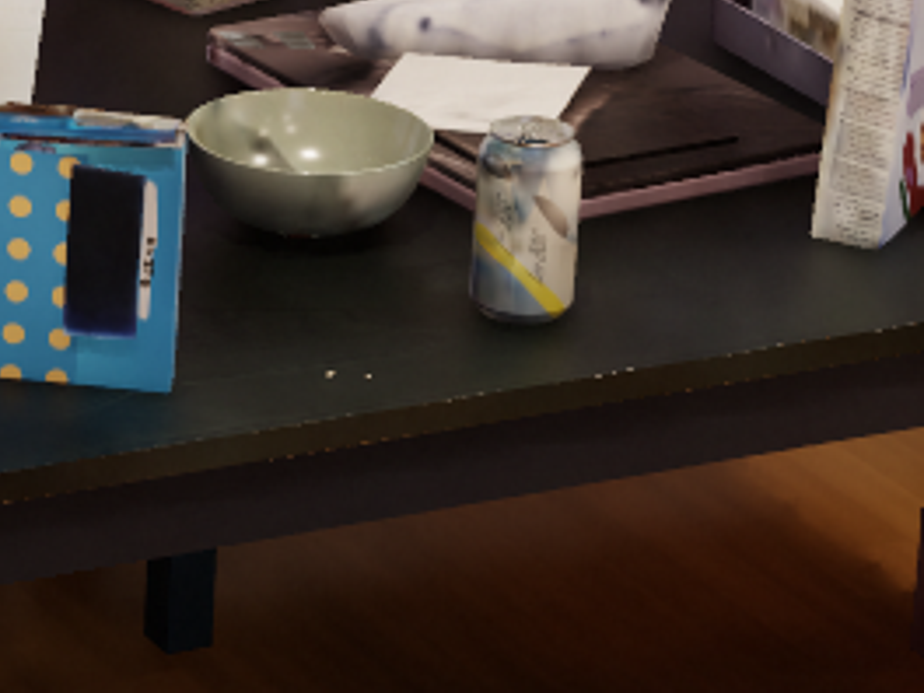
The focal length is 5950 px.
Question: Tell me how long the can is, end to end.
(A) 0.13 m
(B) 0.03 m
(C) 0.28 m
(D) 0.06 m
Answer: (A)

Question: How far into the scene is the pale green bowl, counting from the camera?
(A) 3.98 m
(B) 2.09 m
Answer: (A)

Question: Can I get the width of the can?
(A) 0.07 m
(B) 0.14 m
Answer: (A)

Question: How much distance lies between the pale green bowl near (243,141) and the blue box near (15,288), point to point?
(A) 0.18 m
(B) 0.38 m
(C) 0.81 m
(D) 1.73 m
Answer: (B)

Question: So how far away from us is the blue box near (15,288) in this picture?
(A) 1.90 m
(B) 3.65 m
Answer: (B)

